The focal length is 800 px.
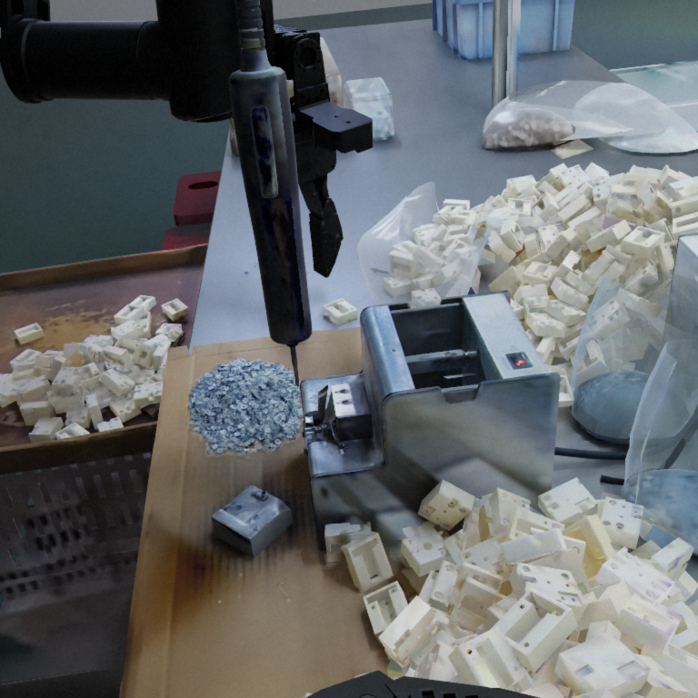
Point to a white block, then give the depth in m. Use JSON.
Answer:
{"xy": [343, 313], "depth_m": 0.944}

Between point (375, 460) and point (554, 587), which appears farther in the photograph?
point (375, 460)

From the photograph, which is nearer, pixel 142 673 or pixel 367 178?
pixel 142 673

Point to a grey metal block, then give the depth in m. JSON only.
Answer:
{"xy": [259, 511], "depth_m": 0.637}

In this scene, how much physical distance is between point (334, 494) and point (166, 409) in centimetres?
27.2

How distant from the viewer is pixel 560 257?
848 mm

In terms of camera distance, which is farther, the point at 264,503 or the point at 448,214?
the point at 448,214

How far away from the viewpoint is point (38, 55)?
78.3 cm

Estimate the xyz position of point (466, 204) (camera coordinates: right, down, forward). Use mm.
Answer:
(161, -197, 1094)

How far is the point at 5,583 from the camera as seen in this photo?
1.129m

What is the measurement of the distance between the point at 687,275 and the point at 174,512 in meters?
0.492

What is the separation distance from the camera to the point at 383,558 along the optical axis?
1.949ft

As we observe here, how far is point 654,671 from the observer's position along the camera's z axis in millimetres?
410

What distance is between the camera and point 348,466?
1.932 feet

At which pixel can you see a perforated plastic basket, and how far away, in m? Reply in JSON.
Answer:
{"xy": [23, 489], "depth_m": 1.280}

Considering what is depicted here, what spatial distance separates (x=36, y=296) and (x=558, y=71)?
1211 millimetres

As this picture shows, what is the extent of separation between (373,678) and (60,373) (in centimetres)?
90.1

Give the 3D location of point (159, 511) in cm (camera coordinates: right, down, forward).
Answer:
(-16.0, 13.7, 67.7)

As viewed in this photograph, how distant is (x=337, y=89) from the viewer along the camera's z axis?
1.420 m

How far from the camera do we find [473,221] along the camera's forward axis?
39.76 inches
